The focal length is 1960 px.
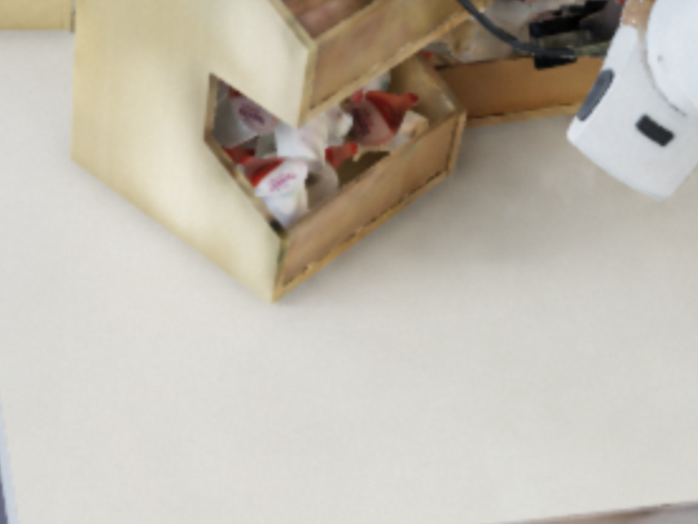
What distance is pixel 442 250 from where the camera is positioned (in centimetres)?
114.0

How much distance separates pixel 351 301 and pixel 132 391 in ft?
0.467

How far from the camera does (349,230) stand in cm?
112.1

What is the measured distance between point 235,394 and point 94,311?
0.310 feet

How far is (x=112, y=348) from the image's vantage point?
1.052 metres

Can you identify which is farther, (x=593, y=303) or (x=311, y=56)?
(x=593, y=303)

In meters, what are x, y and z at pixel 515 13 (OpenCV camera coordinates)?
(0.103, -0.153, 1.212)

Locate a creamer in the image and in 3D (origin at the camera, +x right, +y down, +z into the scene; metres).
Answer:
(270, 175), at (-0.043, -0.047, 1.069)

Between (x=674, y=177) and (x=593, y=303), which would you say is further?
(x=593, y=303)

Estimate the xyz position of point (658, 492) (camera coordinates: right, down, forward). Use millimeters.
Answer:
(164, 122, 1030)

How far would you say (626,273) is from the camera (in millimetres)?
1146

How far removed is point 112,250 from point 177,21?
0.500 feet

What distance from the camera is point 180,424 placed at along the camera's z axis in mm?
1020

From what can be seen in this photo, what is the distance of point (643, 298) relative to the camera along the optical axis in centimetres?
113.3

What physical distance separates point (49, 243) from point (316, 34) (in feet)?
0.711

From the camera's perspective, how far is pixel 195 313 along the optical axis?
1.078 meters

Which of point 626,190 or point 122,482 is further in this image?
point 626,190

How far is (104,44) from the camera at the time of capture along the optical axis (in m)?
1.072
